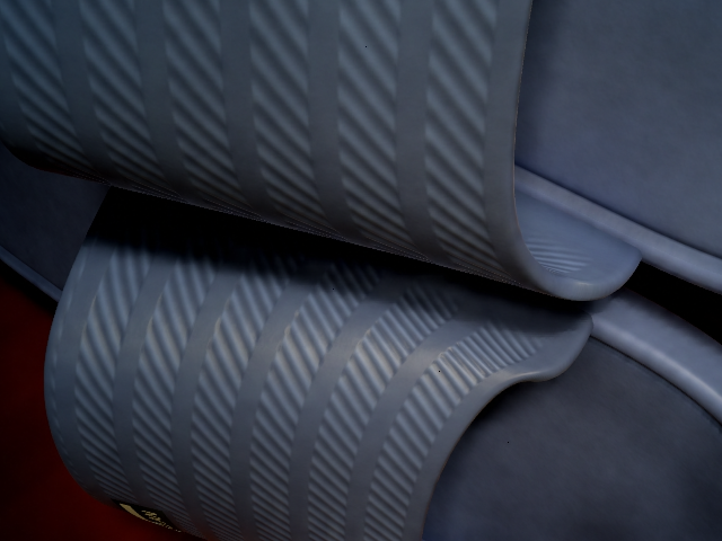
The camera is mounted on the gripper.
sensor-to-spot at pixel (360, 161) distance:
12.0 cm
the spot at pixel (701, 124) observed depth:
13.1 cm
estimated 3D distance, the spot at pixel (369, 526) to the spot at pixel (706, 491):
5.9 cm
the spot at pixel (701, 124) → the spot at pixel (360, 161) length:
4.8 cm
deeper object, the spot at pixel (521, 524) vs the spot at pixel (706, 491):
the spot at pixel (521, 524)
